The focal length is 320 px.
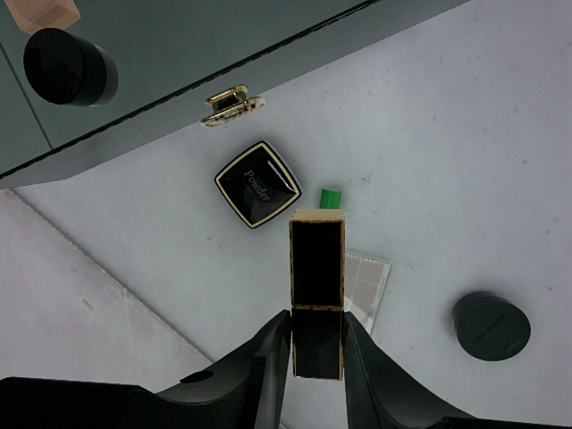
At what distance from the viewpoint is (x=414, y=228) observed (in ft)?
1.03

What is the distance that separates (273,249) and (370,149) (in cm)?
14.0

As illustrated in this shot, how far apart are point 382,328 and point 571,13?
0.32 metres

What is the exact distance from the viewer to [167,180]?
1.118 ft

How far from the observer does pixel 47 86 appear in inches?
8.13

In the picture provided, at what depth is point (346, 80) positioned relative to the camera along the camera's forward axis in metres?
0.29

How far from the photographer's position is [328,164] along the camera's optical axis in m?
0.31

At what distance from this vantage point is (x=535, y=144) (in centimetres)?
28.1

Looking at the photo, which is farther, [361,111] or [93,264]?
[93,264]

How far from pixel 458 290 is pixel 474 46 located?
222mm

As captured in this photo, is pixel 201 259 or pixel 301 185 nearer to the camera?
pixel 301 185

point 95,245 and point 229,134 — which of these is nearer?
point 229,134

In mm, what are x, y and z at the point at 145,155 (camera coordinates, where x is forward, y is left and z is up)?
(338, 147, 61)

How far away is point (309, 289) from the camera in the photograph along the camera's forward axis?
5.32 inches

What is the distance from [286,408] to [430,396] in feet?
1.22

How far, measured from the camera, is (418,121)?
0.29 metres

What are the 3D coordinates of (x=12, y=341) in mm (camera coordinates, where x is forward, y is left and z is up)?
(419, 355, -165)
